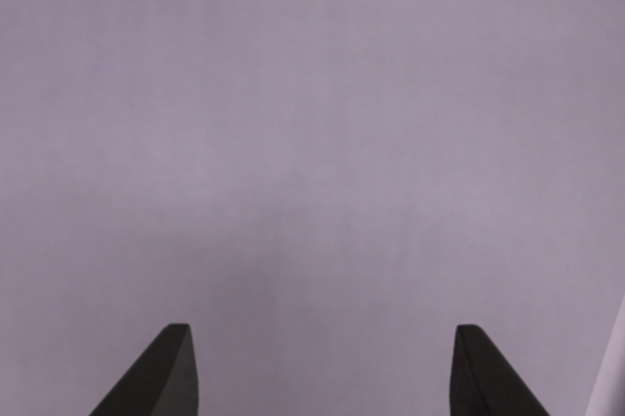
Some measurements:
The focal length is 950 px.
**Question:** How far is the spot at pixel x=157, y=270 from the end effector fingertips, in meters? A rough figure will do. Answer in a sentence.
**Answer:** Distance is 0.10 meters.

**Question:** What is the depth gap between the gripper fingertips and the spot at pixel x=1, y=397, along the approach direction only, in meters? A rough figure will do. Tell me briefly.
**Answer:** 0.06 meters or so.

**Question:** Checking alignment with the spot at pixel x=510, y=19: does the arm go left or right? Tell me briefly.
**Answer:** Right, judging by the image.

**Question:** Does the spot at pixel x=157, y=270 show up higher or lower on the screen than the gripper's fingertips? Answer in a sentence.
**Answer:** In the shot, the spot at pixel x=157, y=270 appears higher than the gripper's fingertips.

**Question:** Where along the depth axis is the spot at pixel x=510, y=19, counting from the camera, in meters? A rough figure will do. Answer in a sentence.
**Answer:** I'd say 0.21 meters.

